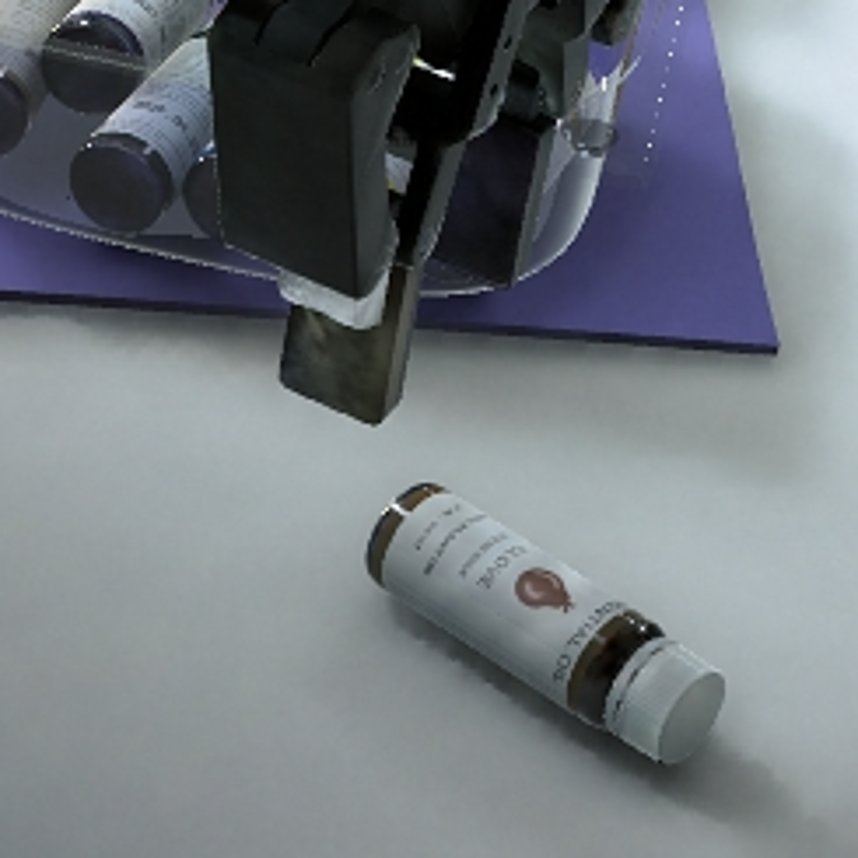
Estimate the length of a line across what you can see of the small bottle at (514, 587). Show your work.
Physical size ≈ 2.3 cm
Opposite edges: (475, 647), (539, 549)
Size in the image = √((539 − 475)² + (647 − 549)²) = 117 px
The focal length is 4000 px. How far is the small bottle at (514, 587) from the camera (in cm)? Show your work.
Depth = focal length × physical size / size in the image = 4000 × 2.3 / 117 = 78.6 cm
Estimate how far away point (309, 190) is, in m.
0.652
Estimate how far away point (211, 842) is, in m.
0.744
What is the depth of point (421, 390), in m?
0.879
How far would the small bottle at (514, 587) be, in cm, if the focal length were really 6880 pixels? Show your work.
Depth = focal length × physical size / size in the image = 6880 × 2.3 / 117 = 135.2 cm
